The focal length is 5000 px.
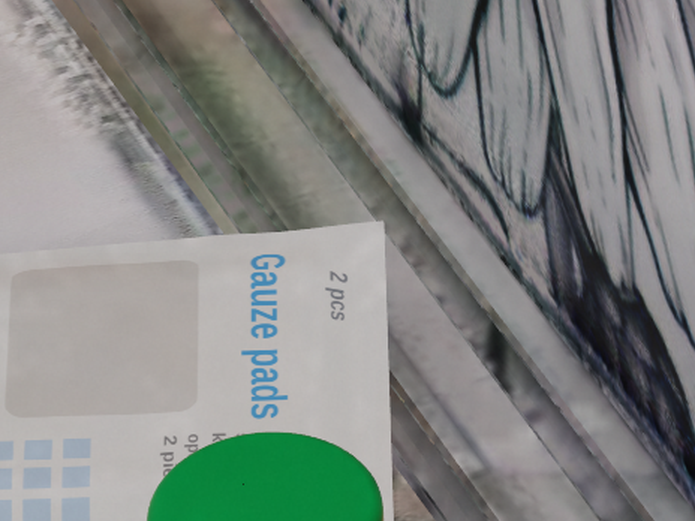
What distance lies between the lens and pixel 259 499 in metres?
0.880

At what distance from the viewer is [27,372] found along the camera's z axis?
1.046 m

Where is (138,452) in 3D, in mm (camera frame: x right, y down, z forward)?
(-43, 40, 1027)

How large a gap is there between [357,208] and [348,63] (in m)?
0.053

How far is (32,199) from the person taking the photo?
109.6 centimetres

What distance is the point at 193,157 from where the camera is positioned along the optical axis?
3.926 ft

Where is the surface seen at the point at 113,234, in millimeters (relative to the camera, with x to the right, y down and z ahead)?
(-51, -6, 1087)

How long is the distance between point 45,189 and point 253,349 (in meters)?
0.076

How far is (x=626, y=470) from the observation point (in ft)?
3.605

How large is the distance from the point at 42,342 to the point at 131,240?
43mm

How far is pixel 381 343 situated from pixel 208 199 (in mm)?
128

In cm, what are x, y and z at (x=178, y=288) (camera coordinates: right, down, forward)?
(-3.6, 0.6, 106.3)

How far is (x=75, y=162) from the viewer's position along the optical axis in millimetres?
1105

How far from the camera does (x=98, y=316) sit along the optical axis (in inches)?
41.63

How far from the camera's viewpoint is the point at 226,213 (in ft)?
3.833

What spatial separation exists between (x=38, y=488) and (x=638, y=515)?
0.149 m

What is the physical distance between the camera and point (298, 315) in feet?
3.465
